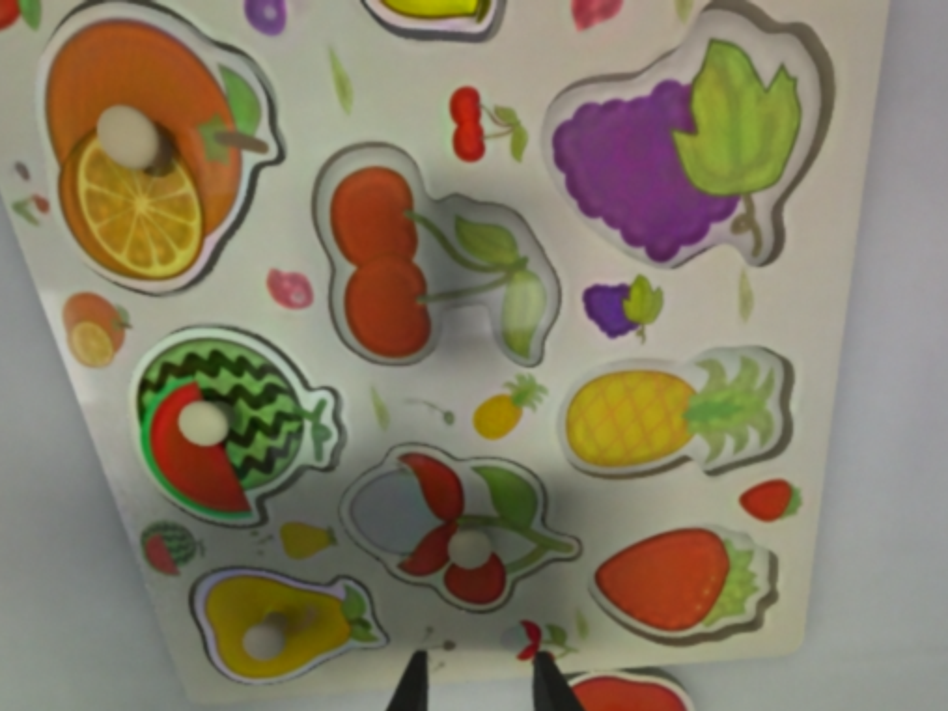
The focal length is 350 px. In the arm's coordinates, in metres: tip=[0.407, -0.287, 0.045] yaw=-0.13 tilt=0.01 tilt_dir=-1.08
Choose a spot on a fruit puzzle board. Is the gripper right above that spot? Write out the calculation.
Fruit puzzle board: at (585, 241)
Where the gripper would land: (475, 574)
Gap right in the image: about 0.028 m
Gap up in the image: about 0.105 m
Image right, in the arm's axes = (cos(yaw), sin(yaw)) = (cos(-0.13), sin(-0.13)) = (0.992, -0.130)
Image up, in the arm's axes = (-sin(yaw), cos(yaw)) = (0.130, 0.992)
Move = gap right * image right + gap up * image up = 0.028 * (0.992, -0.130) + 0.105 * (0.130, 0.992) = (0.041, 0.101) m
Goal = tip + move = (0.407, -0.287) + (0.041, 0.101) = (0.448, -0.186) m
Length of the move = sqrt(0.041^2 + 0.101^2) = 0.109 m
Lined up (within 0.02 m)? 0.109 >= 0.02, so no
